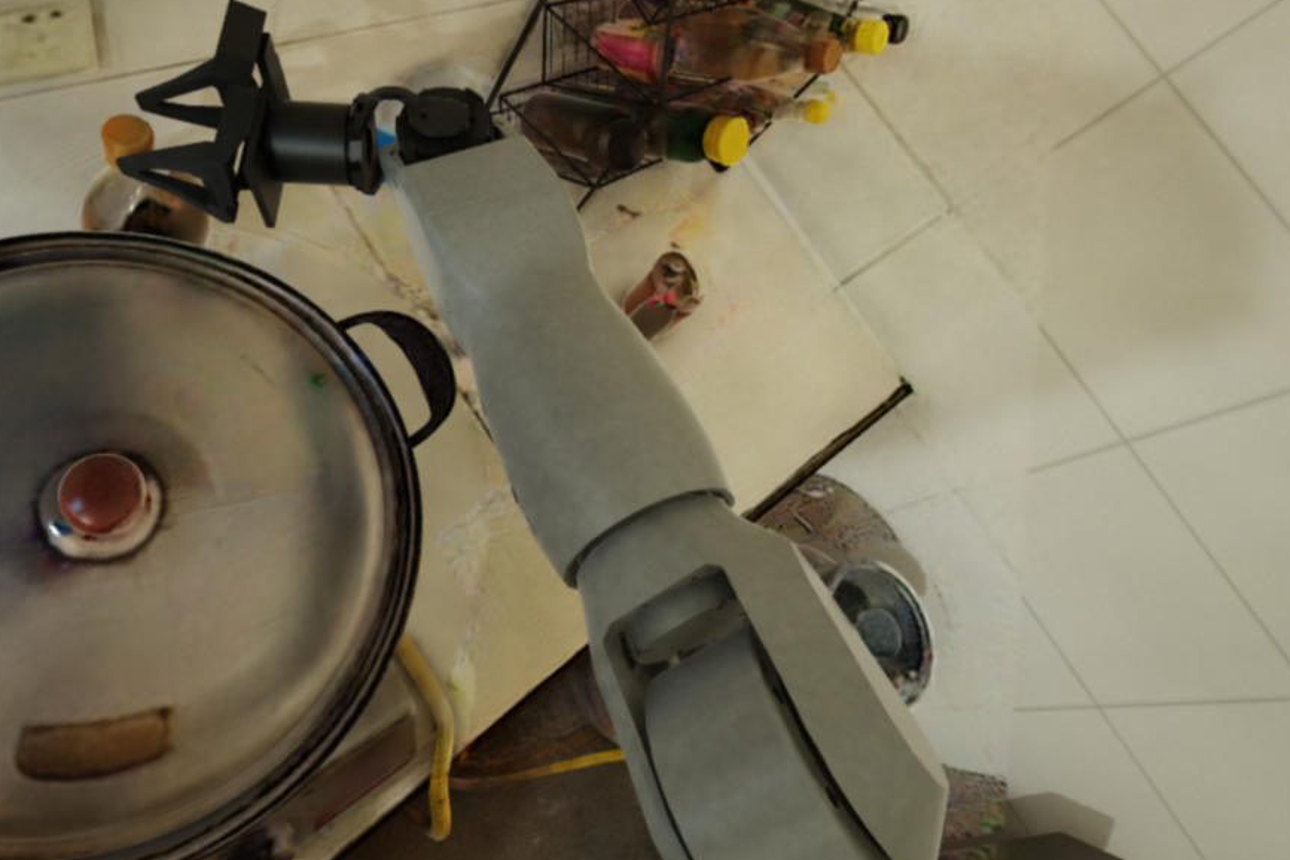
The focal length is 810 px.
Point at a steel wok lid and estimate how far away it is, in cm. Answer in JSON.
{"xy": [91, 527], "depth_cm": 40.1}
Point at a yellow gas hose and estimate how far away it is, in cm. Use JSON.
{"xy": [424, 677], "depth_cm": 69.9}
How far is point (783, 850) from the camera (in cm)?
28.7
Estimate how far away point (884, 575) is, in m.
1.14
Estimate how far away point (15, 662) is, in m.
0.40
